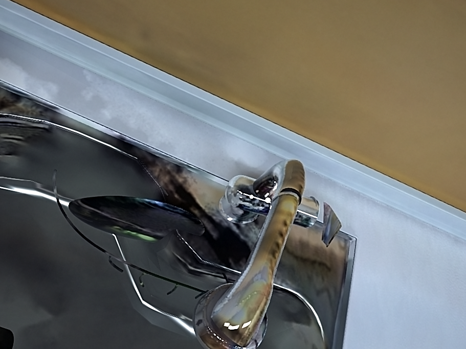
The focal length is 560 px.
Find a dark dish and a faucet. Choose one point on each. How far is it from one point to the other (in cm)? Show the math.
Dark dish: pixel (155, 219), depth ≈ 73.7 cm
Faucet: pixel (282, 192), depth ≈ 56.5 cm
Offset in the image plane ≈ 16.7 cm
Depth offset = 73.7 - 56.5 = 17.2 cm
Total distance = sqrt(offset in the image plane^2 + depth offset^2) = sqrt(16.7^2 + 17.2^2) = 24.0 cm
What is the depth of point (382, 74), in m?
0.70
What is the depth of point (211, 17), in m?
0.69
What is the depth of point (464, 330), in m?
0.86
